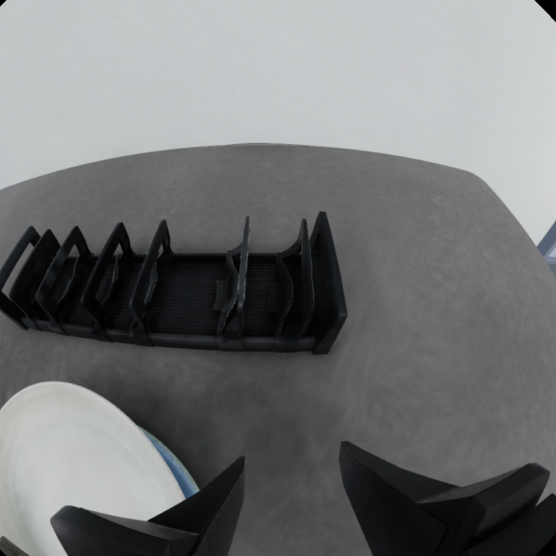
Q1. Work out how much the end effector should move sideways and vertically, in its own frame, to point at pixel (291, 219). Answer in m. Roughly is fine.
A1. It's 0.02 m right and 0.18 m up.

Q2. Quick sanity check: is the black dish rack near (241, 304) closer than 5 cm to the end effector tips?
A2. Nope

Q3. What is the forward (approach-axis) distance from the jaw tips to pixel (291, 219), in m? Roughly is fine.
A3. About 0.26 m along the axis.

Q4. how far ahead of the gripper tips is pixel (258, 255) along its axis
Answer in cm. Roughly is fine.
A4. That'd be 19 cm.

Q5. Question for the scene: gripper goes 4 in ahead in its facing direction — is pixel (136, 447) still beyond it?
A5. Nope

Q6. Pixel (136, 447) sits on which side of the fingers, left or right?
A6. Hmm, left.

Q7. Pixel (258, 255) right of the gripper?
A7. Nope

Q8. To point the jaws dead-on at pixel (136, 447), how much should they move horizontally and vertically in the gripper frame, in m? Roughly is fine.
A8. It's 0.10 m left and 0.03 m down.

